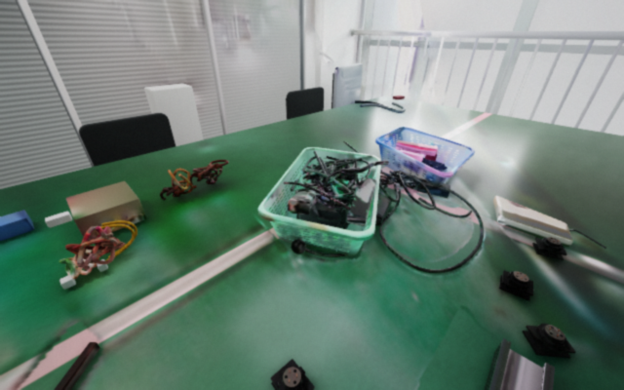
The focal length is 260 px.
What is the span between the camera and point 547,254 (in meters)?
0.63

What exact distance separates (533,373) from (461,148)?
80.8 centimetres

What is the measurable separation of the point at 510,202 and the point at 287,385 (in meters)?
0.80

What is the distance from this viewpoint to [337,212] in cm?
66.2

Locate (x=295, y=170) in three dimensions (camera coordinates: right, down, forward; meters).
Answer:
(-0.051, -0.079, 0.839)

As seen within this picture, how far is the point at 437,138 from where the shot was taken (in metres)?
1.09

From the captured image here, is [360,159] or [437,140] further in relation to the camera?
[437,140]

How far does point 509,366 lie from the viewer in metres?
0.40

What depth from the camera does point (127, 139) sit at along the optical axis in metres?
1.44

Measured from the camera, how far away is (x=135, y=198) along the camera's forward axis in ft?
2.32

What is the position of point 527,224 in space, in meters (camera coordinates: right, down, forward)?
(0.573, 0.079, 0.702)

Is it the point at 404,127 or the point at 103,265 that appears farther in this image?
the point at 404,127

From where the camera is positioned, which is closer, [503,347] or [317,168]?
[503,347]

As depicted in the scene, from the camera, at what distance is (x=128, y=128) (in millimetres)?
1419

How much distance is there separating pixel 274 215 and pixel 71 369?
1.307 ft

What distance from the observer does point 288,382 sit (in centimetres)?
36.7

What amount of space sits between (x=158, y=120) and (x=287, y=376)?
156.6 cm
